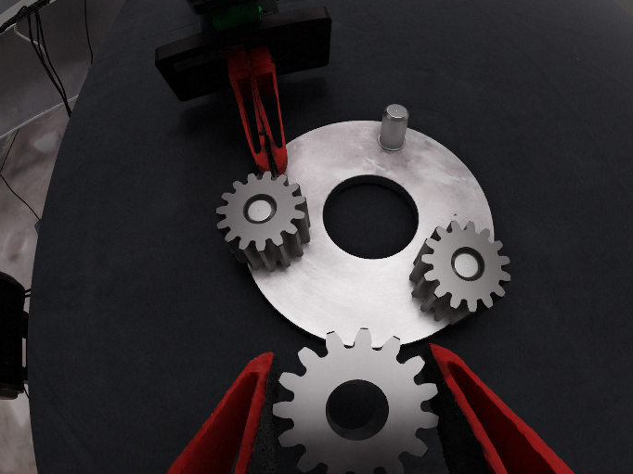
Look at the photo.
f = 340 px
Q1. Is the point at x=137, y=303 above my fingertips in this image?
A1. yes

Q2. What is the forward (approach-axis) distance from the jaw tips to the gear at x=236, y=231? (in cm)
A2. 6.1 centimeters

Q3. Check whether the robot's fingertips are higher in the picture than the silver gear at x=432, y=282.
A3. no

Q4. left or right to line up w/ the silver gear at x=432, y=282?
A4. right

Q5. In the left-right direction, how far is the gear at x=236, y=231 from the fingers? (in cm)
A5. 4.6 centimeters to the left

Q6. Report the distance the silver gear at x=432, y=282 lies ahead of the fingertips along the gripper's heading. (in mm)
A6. 45 millimeters

